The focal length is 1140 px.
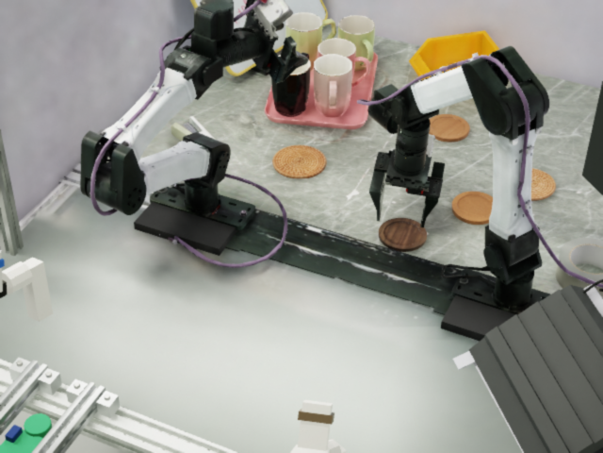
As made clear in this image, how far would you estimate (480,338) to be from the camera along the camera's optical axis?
6.295ft

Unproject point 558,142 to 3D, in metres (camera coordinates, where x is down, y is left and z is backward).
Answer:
(-0.176, -0.536, -2.368)

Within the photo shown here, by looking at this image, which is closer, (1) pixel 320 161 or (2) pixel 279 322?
(2) pixel 279 322

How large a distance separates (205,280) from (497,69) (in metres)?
0.64

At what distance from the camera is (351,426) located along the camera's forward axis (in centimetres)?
179.2

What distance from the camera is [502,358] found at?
146.1 cm

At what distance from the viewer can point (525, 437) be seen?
138.7 cm

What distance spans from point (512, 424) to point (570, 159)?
1030 mm

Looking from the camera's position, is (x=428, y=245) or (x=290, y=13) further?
(x=428, y=245)

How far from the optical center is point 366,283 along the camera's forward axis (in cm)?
202.9

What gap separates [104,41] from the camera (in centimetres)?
225.5

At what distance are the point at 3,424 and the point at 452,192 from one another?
38.03 inches

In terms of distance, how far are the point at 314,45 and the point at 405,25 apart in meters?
0.27

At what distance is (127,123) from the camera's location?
1859 millimetres

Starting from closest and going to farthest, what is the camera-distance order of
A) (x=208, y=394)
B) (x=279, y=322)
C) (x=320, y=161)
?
1. (x=208, y=394)
2. (x=279, y=322)
3. (x=320, y=161)

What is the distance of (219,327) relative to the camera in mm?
1952

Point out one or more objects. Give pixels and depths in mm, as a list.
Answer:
- light pink cup [334,74]: 2431 mm
- dark brown wooden coaster [411,237]: 2121 mm
- woven tan coaster [285,165]: 2288 mm
- orange brown coaster [468,201]: 2203 mm

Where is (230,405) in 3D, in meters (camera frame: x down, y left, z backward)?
(0.287, 0.114, -1.824)
